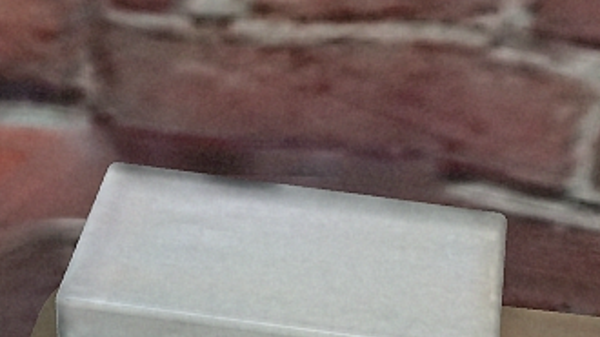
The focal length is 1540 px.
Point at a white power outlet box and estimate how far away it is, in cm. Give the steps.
Location: (273, 297)
Opposite edges: (63, 276), (499, 334)
Apparent span = sqrt((499 - 63)^2 + (334 - 276)^2) = 440 px
Actual span: about 13.9 cm
Distance from the camera = focal length * actual span / apparent span = 1540 * 13.9 / 440 = 48.6 cm
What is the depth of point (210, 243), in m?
0.506
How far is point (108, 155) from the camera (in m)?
0.551
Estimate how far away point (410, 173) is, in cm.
56.2
